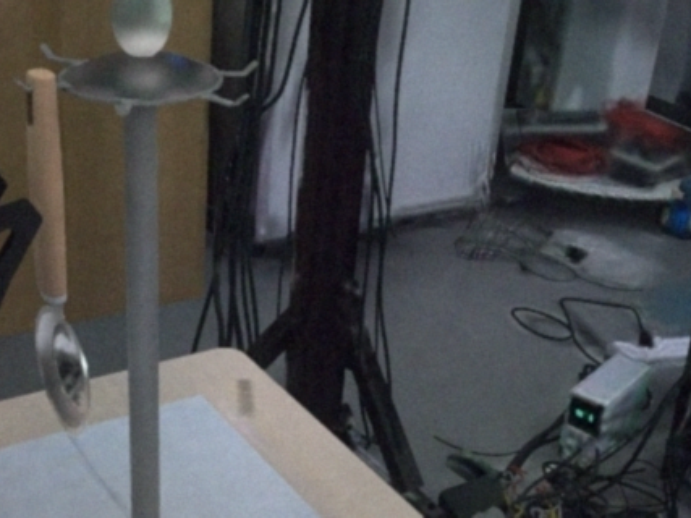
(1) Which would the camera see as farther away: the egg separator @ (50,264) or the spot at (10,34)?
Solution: spot at (10,34)
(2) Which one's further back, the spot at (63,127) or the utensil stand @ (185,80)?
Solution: spot at (63,127)
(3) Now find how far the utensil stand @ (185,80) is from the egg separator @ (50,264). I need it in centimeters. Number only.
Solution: 12
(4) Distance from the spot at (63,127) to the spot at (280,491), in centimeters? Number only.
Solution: 146
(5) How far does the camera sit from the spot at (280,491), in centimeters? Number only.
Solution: 89
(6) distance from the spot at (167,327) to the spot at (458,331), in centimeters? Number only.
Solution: 64
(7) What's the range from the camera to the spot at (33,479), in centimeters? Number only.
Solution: 88
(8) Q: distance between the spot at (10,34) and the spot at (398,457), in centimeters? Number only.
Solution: 105
